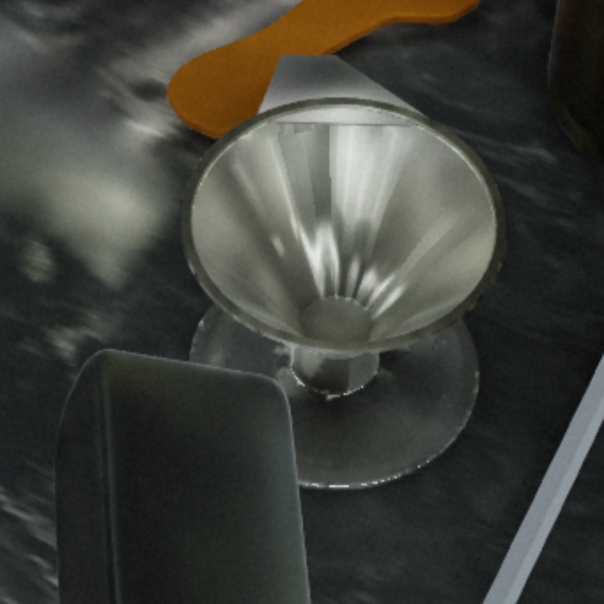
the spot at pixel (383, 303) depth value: 0.96 metres
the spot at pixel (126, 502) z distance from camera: 0.40 metres
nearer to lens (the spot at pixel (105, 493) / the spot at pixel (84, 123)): The spot at pixel (105, 493)
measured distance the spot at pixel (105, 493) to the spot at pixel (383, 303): 0.56 metres
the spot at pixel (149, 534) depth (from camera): 0.40 metres
